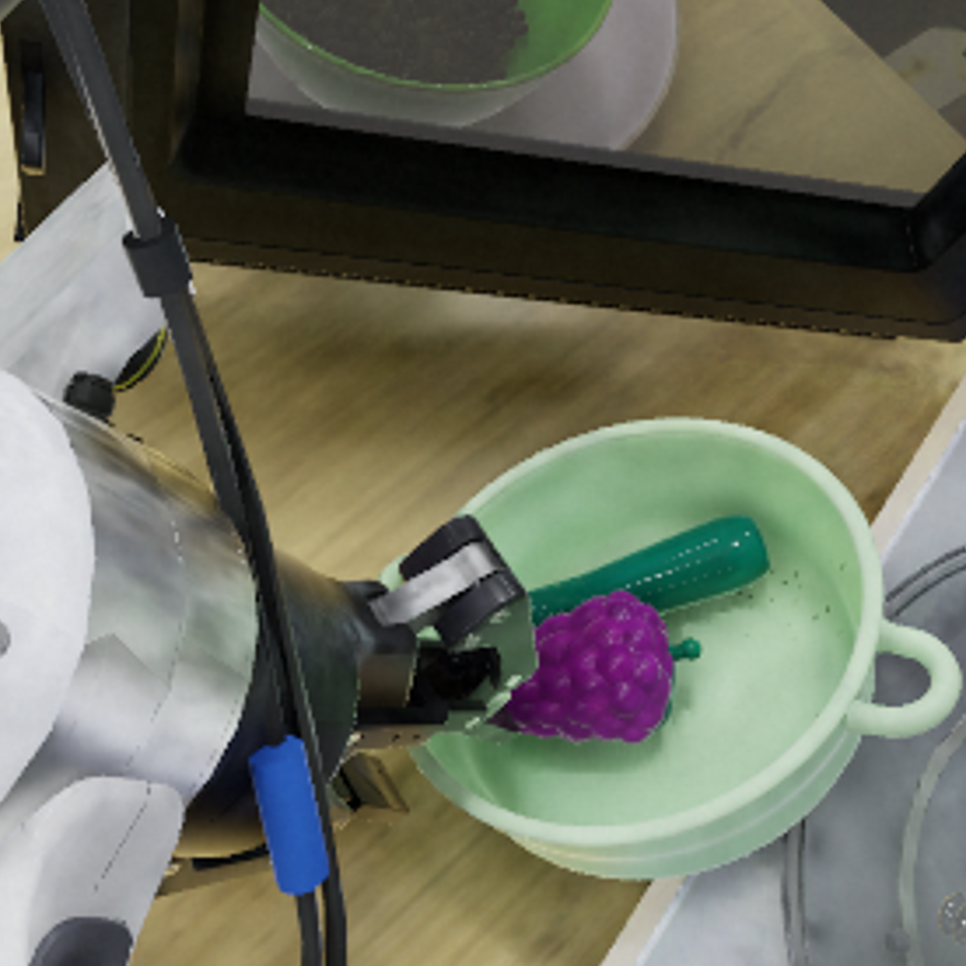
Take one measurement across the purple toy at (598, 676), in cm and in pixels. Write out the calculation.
Actual size ≈ 5.0 cm
Opposite edges: (567, 741), (636, 602)
Apparent size = √((636 - 567)² + (741 - 602)²) = 155 px
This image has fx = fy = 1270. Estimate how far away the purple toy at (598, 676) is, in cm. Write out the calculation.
Distance from the camera = focal length · actual size / apparent size = 1270 · 5.0 / 155 = 41.0 cm
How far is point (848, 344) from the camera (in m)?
0.55
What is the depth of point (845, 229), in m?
0.47
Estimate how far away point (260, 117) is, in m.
0.41
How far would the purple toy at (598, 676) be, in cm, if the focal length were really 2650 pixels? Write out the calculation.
Distance from the camera = focal length · actual size / apparent size = 2650 · 5.0 / 155 = 85.5 cm
